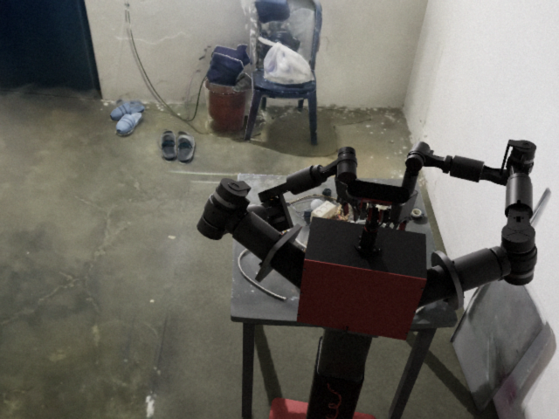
Depth to the spot at (406, 182), please. -> 6 feet
Judging by depth only, is the grey panel at (486, 352) nearer to the viewer than the grey sandal at (187, 153)? (yes/no) -> yes
What is the depth value of the spot at (521, 225)? -> 5 feet
